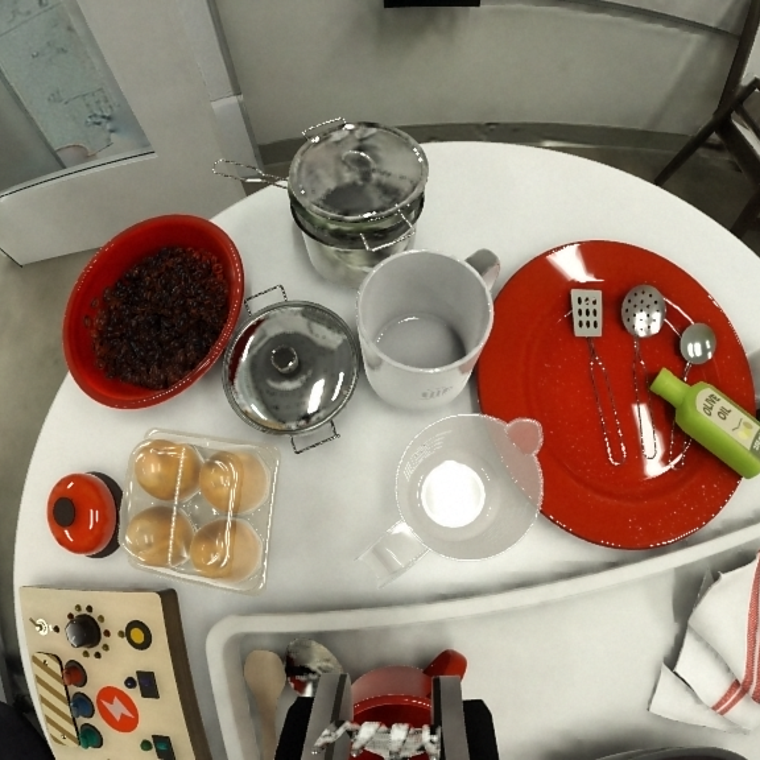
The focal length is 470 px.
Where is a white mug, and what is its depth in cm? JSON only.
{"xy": [441, 327], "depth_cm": 36.3}
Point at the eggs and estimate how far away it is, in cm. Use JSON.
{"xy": [226, 503], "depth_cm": 25.5}
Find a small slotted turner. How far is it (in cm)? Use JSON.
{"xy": [582, 318], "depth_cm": 36.6}
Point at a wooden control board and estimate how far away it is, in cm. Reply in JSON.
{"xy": [122, 686], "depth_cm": 24.8}
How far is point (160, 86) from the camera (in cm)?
72.8
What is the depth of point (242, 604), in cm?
30.1
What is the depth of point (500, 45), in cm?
99.2
